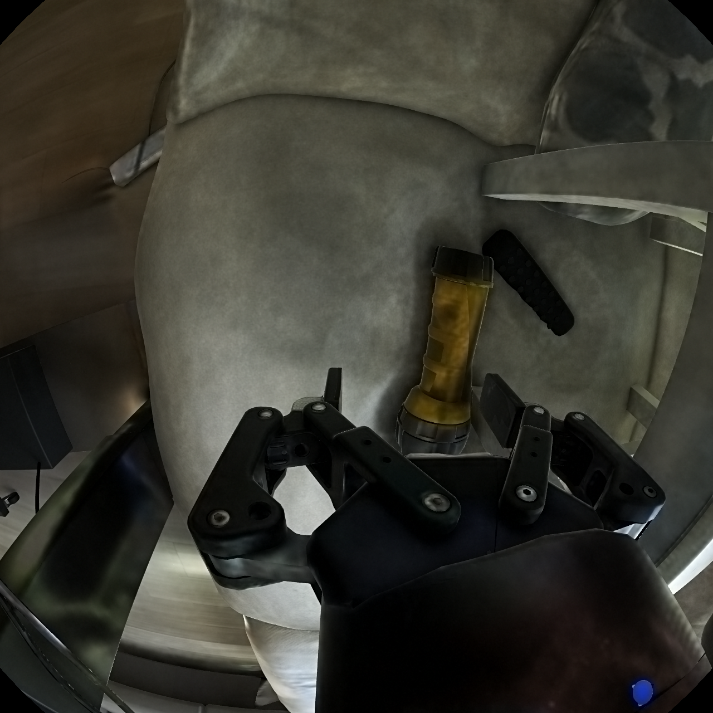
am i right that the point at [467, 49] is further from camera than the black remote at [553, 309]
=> No
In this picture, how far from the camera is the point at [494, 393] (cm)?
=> About 14.8 centimetres
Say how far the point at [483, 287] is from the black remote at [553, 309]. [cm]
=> About 11.9 centimetres
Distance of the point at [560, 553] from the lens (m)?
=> About 0.034 metres
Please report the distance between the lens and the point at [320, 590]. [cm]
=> About 6.6 centimetres
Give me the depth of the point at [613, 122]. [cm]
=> About 14.6 centimetres
